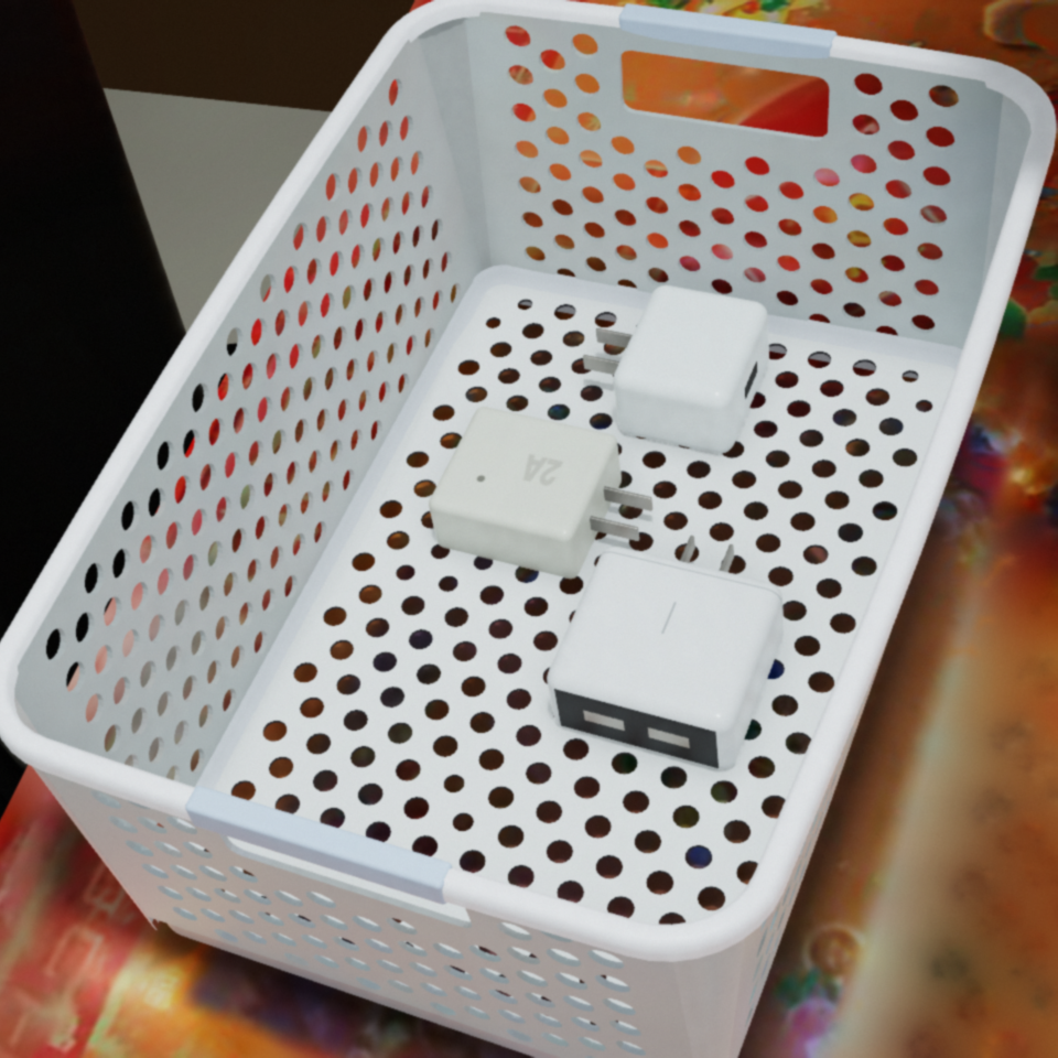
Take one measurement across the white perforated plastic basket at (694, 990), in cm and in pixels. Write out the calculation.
Real size ≈ 31.9 cm
Opposite edges: (319, 982), (672, 10)
Size in pixels = sqrt((672 - 319)^2 + (982 - 10)^2) = 1034 px
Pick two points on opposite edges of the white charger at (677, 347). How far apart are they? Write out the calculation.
Real size ≈ 5.2 cm
Opposite edges: (658, 440), (690, 289)
Size in pixels = sqrt((690 - 658)^2 + (440 - 289)^2) = 154 px
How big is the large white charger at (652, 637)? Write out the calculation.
Real size ≈ 6.0 cm
Opposite edges: (576, 608), (766, 681)
Size in pixels = sqrt((766 - 576)^2 + (681 - 608)^2) = 204 px
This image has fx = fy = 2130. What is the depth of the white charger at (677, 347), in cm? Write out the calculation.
Depth = focal length * real size / size in pixels = 2130 * 5.2 / 154 = 71.9 cm
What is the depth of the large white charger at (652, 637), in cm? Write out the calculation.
Depth = focal length * real size / size in pixels = 2130 * 6.0 / 204 = 62.6 cm
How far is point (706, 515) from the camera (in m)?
0.684
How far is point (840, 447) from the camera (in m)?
0.692
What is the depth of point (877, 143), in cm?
66.1
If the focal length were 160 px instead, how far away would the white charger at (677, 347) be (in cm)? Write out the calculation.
Depth = focal length * real size / size in pixels = 160 * 5.2 / 154 = 5.4 cm
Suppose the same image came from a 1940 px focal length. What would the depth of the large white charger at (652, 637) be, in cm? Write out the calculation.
Depth = focal length * real size / size in pixels = 1940 * 6.0 / 204 = 57.1 cm
